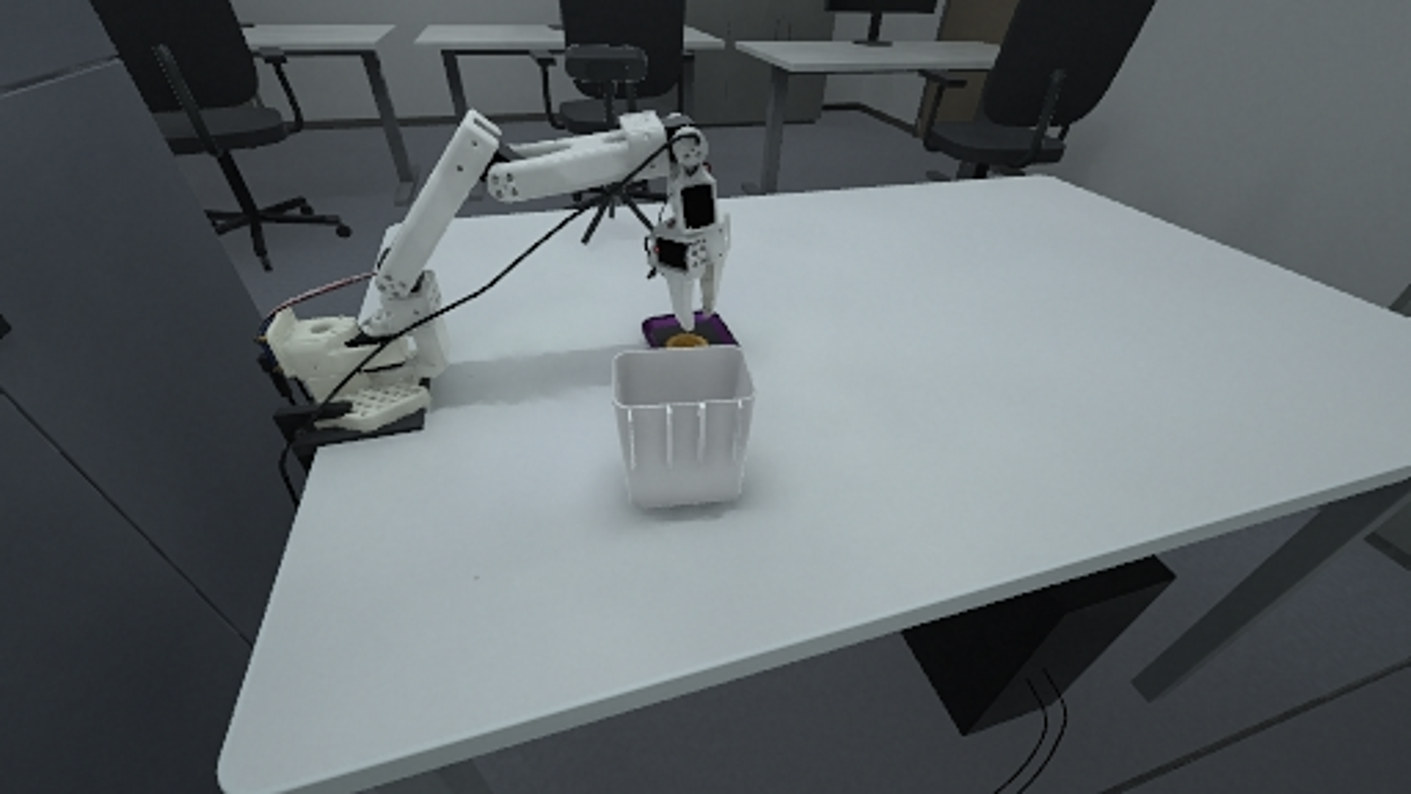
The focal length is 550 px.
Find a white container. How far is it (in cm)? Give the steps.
Location: (695, 392)
Edge pixels: (681, 347), (692, 503)
Span in the image = √((692 − 681)² + (503 − 347)²) = 156 px
True span ≈ 11.5 cm
Distance = focal length × true span / span in the image = 550 × 11.5 / 156 = 40.5 cm
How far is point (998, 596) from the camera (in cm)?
37.8
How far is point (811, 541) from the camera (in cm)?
38.8
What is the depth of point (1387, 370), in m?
0.58
